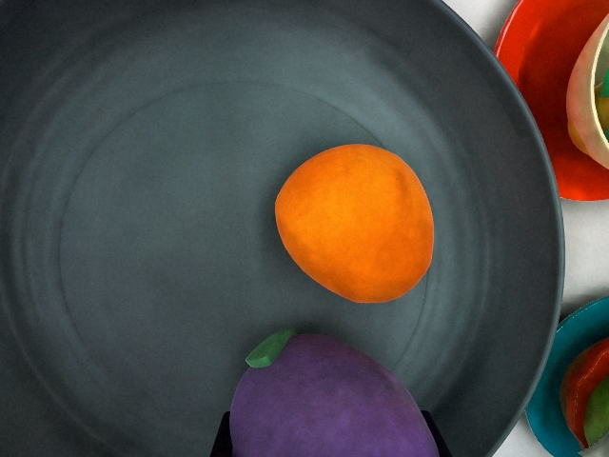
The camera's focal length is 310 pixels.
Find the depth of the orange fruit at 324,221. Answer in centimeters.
About 9.5 cm.
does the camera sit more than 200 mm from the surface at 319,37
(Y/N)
N
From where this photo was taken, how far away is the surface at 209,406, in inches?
The depth is 6.1 in.
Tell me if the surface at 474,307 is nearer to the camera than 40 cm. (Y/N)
Y
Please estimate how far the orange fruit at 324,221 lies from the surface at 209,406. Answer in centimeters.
Roughly 12.2 cm in a straight line.
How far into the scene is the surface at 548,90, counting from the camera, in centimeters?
Around 13.5 cm.
